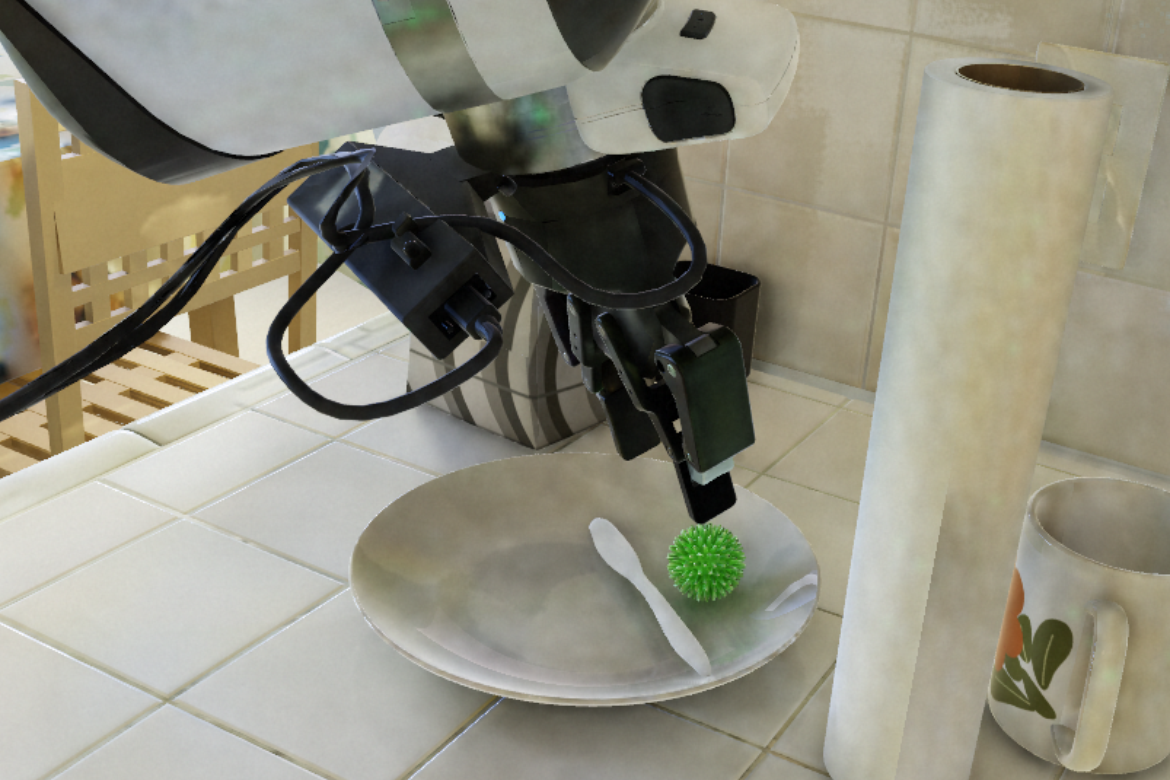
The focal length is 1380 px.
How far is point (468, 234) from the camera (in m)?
0.46
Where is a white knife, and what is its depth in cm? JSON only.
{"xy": [689, 645], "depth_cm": 59.9}
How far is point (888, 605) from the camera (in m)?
0.51
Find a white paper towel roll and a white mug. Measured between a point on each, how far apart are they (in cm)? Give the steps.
White paper towel roll: at (969, 465), depth ≈ 47.5 cm
White mug: at (1122, 547), depth ≈ 61.2 cm
Offset in the image plane ≈ 10.0 cm
Depth offset = 61.2 - 47.5 = 13.7 cm
Straight-line distance = √(offset in the image plane² + depth offset²) = √(10.0² + 13.7²) = 17.0 cm
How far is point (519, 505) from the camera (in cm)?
71.1
